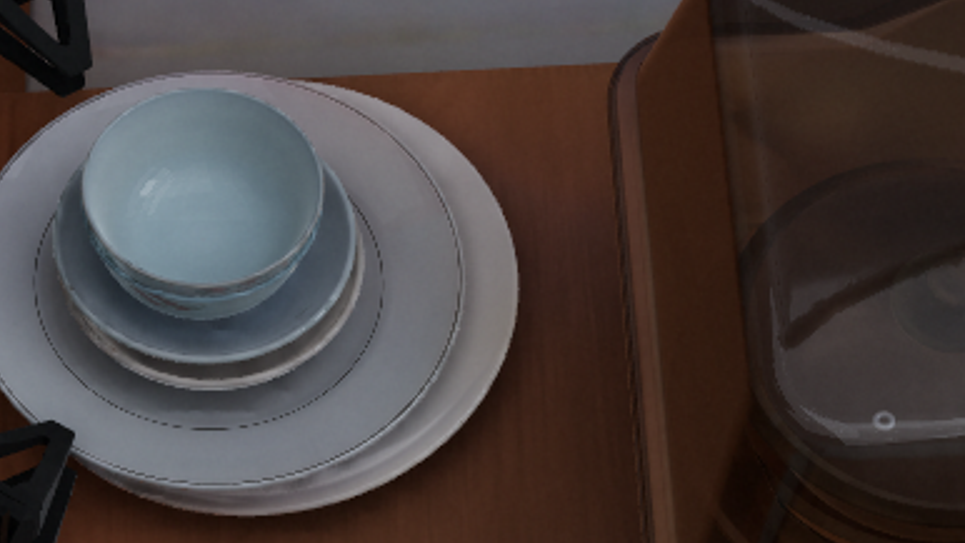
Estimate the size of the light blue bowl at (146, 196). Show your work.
Real size ≈ 11.6 cm
Opposite edges: (82, 192), (325, 192)
Size in pixels = 325 − 82 = 243 px
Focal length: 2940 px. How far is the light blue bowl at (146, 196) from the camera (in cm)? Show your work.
Distance from the camera = focal length × real size ÷ size in pixels = 2940 × 11.6 ÷ 243 = 140.3 cm
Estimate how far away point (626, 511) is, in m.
1.432
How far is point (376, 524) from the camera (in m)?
1.432
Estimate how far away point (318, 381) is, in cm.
145.3
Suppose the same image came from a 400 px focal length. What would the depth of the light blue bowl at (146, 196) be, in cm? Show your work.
Distance from the camera = focal length × real size ÷ size in pixels = 400 × 11.6 ÷ 243 = 19.1 cm
